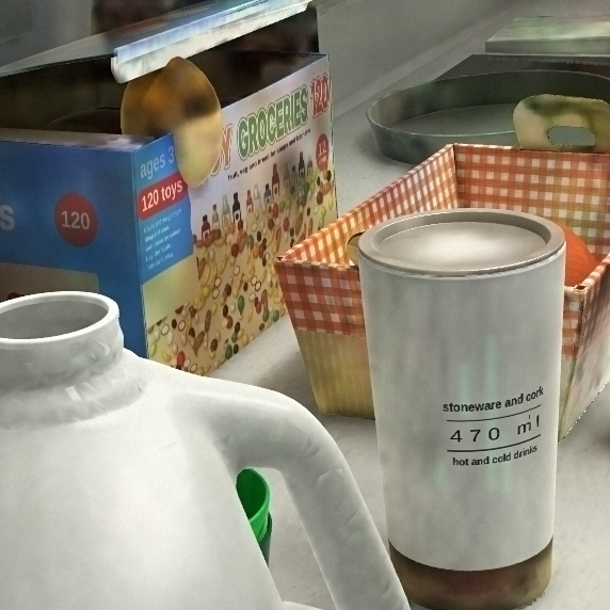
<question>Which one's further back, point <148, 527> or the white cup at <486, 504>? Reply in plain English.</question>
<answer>The white cup at <486, 504> sits farther back.</answer>
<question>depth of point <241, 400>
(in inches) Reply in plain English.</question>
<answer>Maybe 14.4 in.</answer>
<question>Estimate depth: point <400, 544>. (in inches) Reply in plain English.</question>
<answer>The depth is 27.2 in.</answer>
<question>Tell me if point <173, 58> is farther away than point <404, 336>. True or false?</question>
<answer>True.</answer>
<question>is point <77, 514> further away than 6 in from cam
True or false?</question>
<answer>True.</answer>
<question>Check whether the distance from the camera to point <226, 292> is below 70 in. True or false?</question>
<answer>True.</answer>
